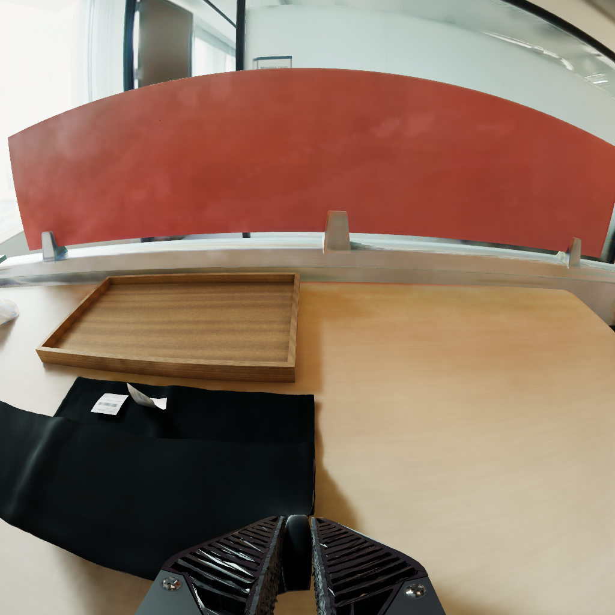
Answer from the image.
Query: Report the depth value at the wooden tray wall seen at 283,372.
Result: 33.9 centimetres
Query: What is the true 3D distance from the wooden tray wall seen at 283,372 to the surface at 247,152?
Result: 38.3 centimetres
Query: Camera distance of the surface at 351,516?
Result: 21.2 centimetres
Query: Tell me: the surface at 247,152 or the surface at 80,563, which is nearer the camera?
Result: the surface at 80,563
